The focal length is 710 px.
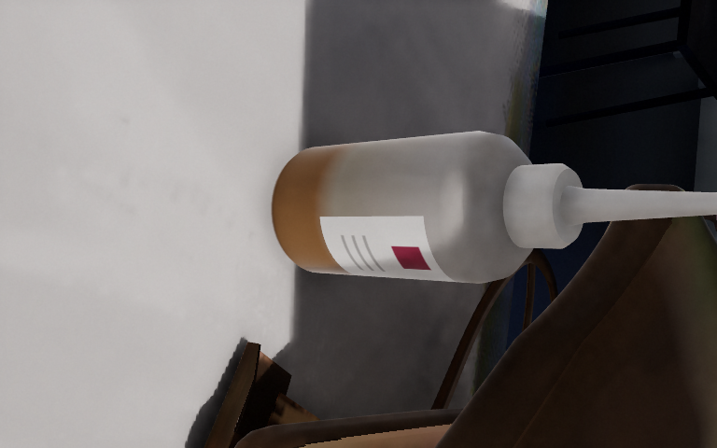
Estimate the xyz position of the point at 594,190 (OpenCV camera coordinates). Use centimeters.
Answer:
(7.6, -1.1, 23.1)

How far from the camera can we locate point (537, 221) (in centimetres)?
23.2

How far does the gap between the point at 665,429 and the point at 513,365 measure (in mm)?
93

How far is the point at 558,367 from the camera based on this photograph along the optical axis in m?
0.268

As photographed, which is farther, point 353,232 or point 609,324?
point 609,324

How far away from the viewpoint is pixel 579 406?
0.262 m

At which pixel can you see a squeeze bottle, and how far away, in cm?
(377,189), 26.0 cm

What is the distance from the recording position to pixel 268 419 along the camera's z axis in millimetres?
299

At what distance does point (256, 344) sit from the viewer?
283 millimetres

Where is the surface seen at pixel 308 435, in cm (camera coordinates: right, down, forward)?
(-1.9, 7.8, 26.4)

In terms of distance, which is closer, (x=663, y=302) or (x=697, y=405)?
(x=663, y=302)

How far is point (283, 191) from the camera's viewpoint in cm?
29.3

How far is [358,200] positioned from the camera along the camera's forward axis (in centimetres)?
26.5

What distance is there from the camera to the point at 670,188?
35.9 cm

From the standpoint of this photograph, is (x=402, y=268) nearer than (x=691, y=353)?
Yes

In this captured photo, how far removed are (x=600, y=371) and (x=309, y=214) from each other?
0.421ft

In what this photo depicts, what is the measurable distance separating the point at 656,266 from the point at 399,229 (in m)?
0.138

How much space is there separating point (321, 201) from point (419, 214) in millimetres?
48
